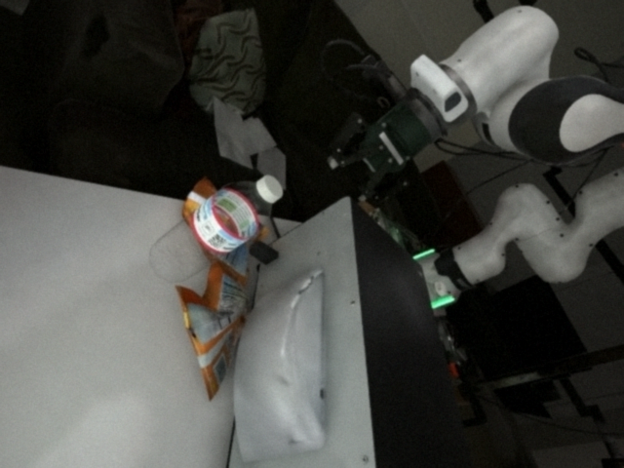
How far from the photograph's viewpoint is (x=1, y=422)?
0.873 ft

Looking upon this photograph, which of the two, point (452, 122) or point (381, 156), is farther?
point (381, 156)

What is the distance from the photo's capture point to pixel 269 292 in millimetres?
487

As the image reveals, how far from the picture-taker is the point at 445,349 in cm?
101.9

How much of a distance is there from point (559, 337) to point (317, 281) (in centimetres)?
141.5

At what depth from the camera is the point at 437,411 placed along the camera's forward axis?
37.6 cm

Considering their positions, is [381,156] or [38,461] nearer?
[38,461]

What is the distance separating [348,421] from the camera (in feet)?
0.97

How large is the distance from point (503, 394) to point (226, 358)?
3.203 ft

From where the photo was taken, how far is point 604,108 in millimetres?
380

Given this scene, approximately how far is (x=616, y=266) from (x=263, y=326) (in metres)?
1.00

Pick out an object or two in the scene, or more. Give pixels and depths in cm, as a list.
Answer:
- orange snack bag [216, 345]: 38.5 cm
- clear water bottle [197, 250]: 38.1 cm

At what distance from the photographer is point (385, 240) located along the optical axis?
0.50 meters

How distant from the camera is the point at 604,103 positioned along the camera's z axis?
37.9 centimetres

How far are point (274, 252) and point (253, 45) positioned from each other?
41.47 inches

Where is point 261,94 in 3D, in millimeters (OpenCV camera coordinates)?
(-205, -571, 1404)

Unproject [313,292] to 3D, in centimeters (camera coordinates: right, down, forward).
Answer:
(0.2, 6.7, 40.1)
